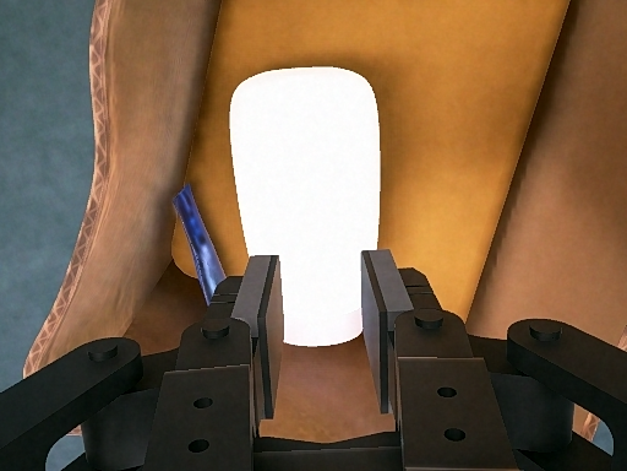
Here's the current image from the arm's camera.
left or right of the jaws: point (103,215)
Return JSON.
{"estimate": "left"}

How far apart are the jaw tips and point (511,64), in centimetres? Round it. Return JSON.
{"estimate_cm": 13}

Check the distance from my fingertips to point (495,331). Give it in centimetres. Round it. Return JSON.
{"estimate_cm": 12}

